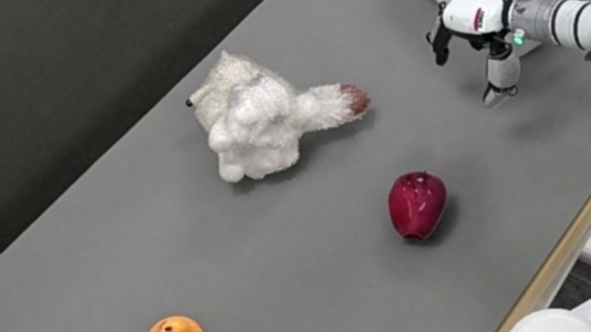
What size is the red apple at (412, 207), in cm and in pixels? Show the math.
True size ≈ 8.7 cm
Edges: (399, 235), (430, 173)
Size in the image = sqrt((430 - 399)^2 + (235 - 173)^2) = 69 px
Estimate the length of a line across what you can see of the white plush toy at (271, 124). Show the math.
True size ≈ 14.0 cm
Edges: (257, 178), (285, 77)
Size in the image = sqrt((285 - 257)^2 + (178 - 77)^2) = 105 px
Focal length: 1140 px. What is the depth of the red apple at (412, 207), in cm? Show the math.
Depth = focal length * true size / size in the image = 1140 * 8.7 / 69 = 143.7 cm
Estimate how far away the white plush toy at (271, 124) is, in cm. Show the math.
Depth = focal length * true size / size in the image = 1140 * 14.0 / 105 = 152.0 cm
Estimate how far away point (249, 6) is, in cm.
210.2
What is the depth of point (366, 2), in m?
1.752
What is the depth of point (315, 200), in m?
1.514
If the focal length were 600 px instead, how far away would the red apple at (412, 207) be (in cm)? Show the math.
Depth = focal length * true size / size in the image = 600 * 8.7 / 69 = 75.7 cm
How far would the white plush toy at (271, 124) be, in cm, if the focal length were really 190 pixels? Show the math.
Depth = focal length * true size / size in the image = 190 * 14.0 / 105 = 25.3 cm
